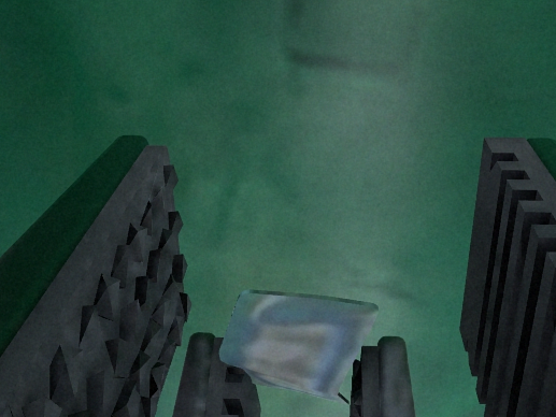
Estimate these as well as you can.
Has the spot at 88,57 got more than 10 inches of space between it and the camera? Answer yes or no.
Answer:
no
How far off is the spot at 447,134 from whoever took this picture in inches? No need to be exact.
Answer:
6
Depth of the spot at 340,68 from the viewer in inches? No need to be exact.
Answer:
6
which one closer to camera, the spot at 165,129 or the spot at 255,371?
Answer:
spot at 255,371
